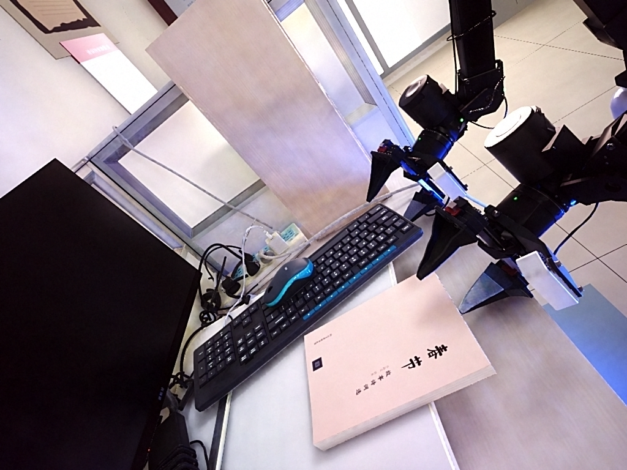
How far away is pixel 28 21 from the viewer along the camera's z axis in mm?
980

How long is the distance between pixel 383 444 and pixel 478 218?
0.26m

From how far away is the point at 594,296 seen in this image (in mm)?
1129

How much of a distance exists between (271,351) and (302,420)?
12.1 centimetres

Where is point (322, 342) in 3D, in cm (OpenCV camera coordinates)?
(1.3, 15.1, 50.8)

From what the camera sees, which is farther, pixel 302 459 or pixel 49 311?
pixel 49 311

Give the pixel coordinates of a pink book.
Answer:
[374, 374]

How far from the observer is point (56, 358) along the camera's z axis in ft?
1.43

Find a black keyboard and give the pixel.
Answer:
(332, 278)

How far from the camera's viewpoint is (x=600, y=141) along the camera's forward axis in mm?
343

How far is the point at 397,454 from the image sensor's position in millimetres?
366

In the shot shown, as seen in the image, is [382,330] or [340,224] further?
[340,224]

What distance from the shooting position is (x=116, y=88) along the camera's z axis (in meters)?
1.17

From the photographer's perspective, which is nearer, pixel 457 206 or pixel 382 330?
pixel 457 206

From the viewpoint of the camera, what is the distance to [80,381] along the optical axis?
0.44m

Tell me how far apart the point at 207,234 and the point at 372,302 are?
583 millimetres

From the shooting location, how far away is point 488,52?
52.7cm

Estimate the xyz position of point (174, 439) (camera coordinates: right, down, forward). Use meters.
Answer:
(-0.202, 0.298, 0.526)

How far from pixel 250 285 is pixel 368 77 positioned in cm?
53.5
